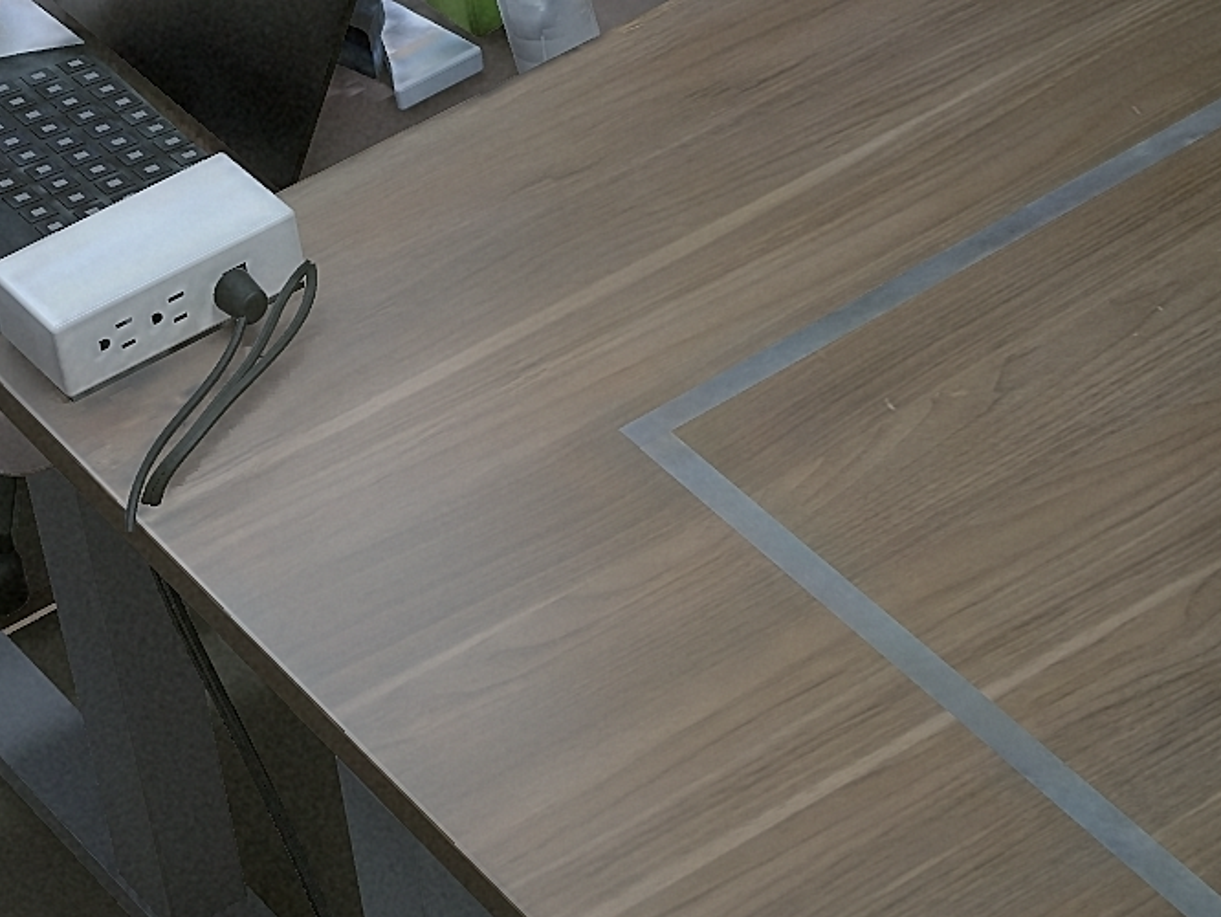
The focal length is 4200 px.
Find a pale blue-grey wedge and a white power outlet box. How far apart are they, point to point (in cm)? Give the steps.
Pale blue-grey wedge: at (413, 72), depth ≈ 239.1 cm
White power outlet box: at (165, 237), depth ≈ 205.6 cm
Offset across the image ≈ 17.2 cm
Depth offset = 239.1 − 205.6 = 33.5 cm
Straight-line distance = √(offset across the image² + depth offset²) = √(17.2² + 33.5²) = 37.7 cm
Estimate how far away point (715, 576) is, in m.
1.894
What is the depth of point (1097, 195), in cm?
206.5
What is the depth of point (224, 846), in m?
2.909
